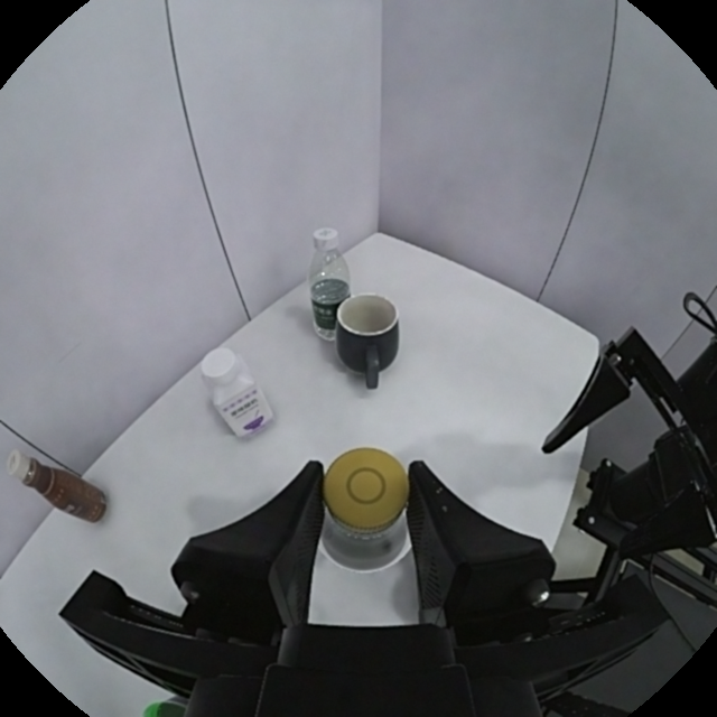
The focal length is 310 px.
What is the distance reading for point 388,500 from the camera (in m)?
0.095

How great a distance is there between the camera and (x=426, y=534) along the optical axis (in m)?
0.078

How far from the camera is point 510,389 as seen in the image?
42.5 cm

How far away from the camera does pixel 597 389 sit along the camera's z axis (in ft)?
0.416

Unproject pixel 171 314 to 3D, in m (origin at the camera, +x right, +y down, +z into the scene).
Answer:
(-0.265, -0.063, 0.381)

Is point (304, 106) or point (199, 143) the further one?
point (304, 106)

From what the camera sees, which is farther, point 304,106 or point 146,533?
point 304,106

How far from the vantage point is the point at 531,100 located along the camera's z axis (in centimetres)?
31.5

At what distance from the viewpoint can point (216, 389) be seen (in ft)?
0.999

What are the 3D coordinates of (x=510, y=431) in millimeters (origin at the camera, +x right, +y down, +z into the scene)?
(209, 101, 382)

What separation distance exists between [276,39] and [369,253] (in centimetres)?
46.9

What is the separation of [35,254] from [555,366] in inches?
28.86

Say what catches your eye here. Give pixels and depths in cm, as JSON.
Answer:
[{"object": "clear water bottle", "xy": [331, 266], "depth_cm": 38.2}, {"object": "brown bottle", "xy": [25, 463], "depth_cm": 18.0}, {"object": "white yogurt bottle", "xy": [241, 393], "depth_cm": 31.9}, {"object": "dark blue grey mug", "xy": [364, 340], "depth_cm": 38.1}]

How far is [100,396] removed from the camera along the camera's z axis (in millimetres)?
323

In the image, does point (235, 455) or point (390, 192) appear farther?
point (390, 192)

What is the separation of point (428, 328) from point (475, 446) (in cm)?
21.3

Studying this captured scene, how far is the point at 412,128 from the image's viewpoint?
1.576ft

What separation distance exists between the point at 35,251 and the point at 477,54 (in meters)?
0.673
